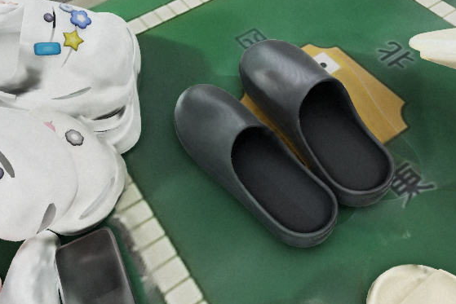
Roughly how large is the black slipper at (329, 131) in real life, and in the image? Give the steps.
Real span ≈ 28.5 cm
Edge pixels: (255, 43), (383, 195)
Span in pixels = √((383 − 255)² + (195 − 43)²) = 199 px
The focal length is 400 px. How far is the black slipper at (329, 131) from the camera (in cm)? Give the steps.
Depth = focal length × real span ÷ span in pixels = 400 × 28.5 ÷ 199 = 57.3 cm
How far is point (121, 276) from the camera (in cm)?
49.2
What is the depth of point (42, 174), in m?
0.429
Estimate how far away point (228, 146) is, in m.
0.508
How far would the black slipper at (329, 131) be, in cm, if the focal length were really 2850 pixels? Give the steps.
Depth = focal length × real span ÷ span in pixels = 2850 × 28.5 ÷ 199 = 408.2 cm
